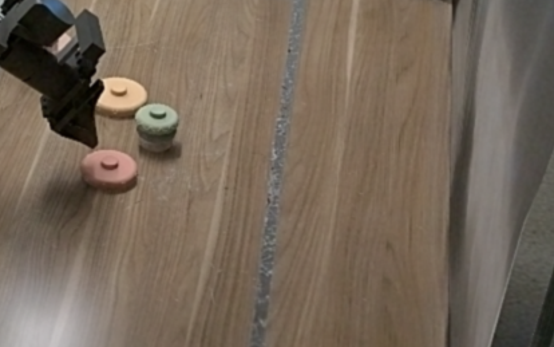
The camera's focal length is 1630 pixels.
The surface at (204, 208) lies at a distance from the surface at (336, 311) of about 0.28 meters.
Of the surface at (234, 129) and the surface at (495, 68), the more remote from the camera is the surface at (234, 129).
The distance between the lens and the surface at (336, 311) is 2.25 meters.
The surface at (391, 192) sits 2.49 meters from the camera.
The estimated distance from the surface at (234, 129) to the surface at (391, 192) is 0.27 meters.
